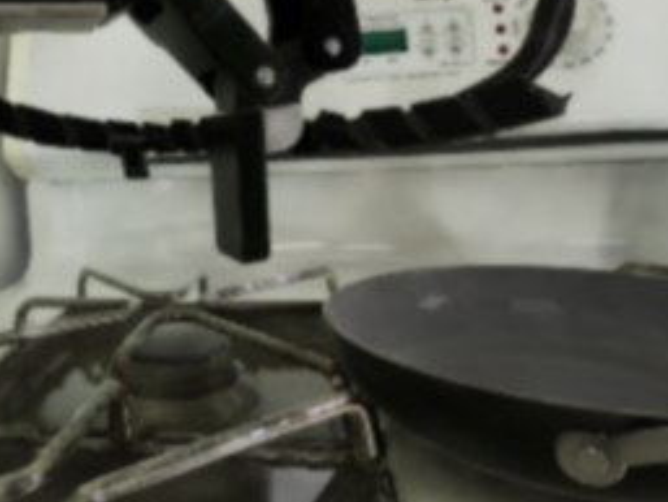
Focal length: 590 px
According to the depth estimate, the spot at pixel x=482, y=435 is 22.5 cm from the camera.
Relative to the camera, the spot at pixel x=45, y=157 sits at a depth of 47.1 cm.
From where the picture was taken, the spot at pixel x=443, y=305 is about 39.2 cm away.
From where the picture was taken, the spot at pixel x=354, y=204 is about 54.2 cm away.
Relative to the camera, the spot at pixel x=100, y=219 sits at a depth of 53.1 cm.
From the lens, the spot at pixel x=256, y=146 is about 13.7 cm away.
